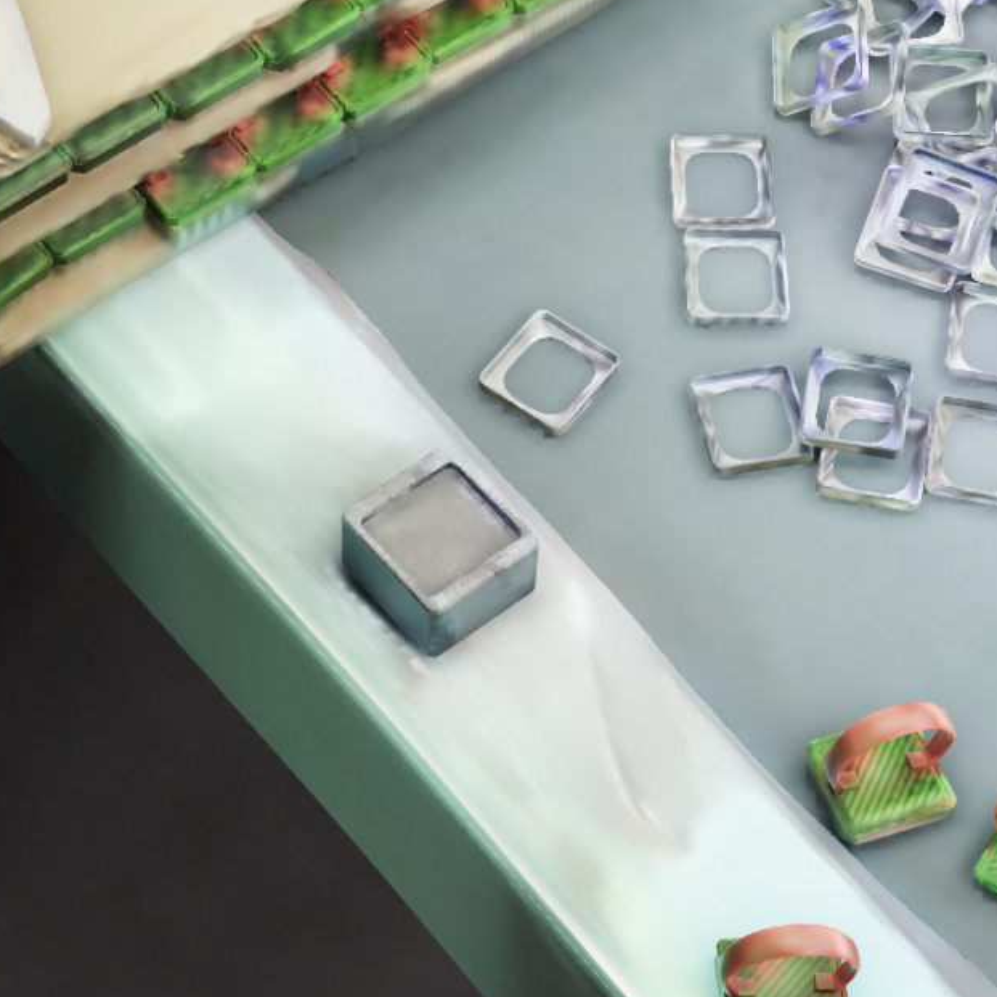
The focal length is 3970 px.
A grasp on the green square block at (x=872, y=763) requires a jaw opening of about 0.05 metres.
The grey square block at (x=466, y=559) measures 0.06 metres across.
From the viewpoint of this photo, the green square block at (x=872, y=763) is 1.47 metres away.
